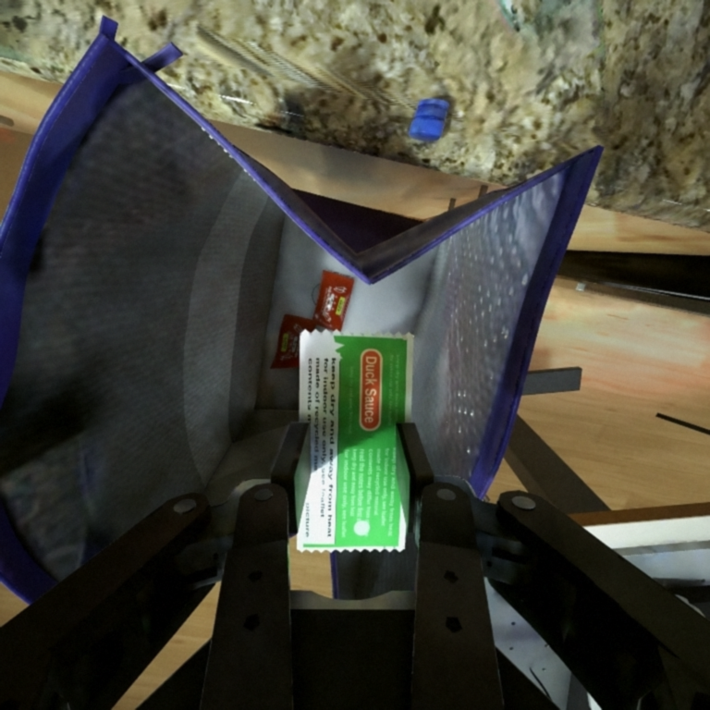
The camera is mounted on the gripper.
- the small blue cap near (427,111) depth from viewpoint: 0.247 metres.
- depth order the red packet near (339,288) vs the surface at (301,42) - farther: The red packet near (339,288).
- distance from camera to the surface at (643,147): 0.277 metres.
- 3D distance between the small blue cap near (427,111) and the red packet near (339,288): 0.266 metres.
